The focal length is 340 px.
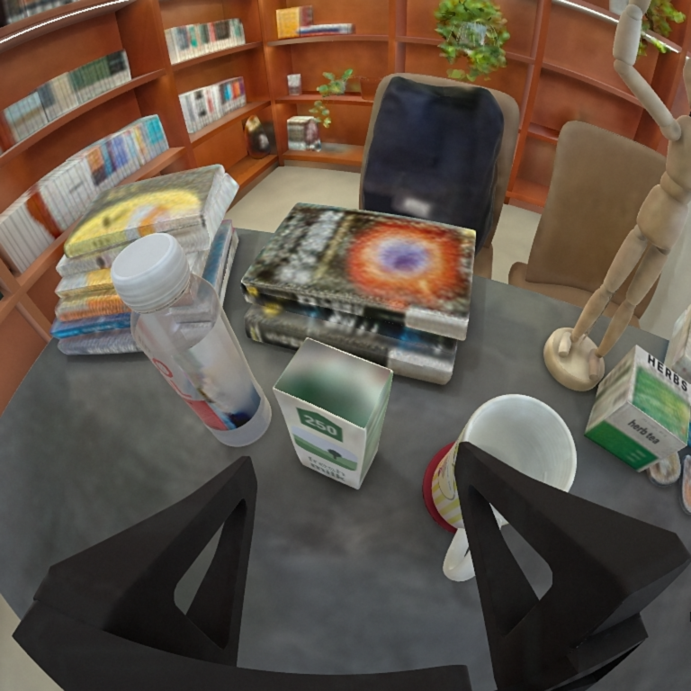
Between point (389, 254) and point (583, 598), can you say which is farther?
point (389, 254)

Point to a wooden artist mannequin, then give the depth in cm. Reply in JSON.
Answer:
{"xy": [657, 225], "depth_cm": 16.8}

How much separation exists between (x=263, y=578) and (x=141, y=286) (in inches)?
8.90

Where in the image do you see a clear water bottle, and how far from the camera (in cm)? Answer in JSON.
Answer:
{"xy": [189, 356], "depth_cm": 17.6}

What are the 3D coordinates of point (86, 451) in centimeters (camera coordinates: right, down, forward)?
(-27.3, 11.2, 27.8)

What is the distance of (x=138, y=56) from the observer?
96.8 cm

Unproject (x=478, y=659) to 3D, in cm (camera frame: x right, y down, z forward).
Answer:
(10.2, 24.1, 17.0)

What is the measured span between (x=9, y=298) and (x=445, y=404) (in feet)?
4.469

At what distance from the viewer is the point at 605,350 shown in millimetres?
279

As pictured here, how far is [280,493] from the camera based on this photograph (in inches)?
10.31

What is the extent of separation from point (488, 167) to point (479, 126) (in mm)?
99

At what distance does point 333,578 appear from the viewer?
0.220 m

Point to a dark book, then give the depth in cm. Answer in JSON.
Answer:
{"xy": [318, 249], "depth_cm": 35.9}

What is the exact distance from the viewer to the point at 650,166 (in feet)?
1.770

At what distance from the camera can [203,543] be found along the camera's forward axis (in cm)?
6.6

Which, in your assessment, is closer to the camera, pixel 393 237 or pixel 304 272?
pixel 304 272

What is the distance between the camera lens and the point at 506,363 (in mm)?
329

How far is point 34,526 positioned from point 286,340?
0.357 m

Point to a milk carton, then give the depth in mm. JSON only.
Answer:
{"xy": [350, 388], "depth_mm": 172}

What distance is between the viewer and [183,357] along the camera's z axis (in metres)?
0.174
